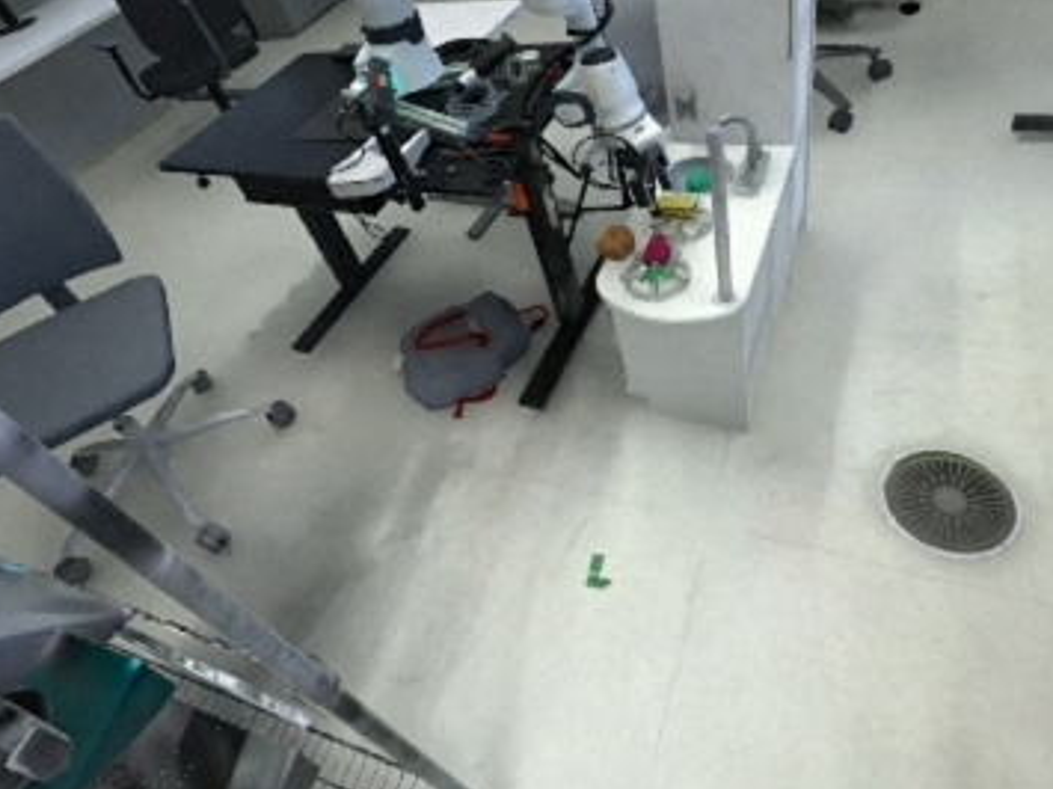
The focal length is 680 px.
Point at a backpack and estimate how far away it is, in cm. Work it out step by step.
Position in the image: (482, 348)
Edge pixels: (431, 317), (509, 376)
Size in pixels = sqrt((509 - 431)**2 + (376 - 317)**2) = 98 px
True size ~ 29.1 cm
Distance from the camera = focal length * true size / size in pixels = 680 * 29.1 / 98 = 201.9 cm
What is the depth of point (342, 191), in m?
1.344
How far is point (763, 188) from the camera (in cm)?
147.1
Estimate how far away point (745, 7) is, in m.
1.379
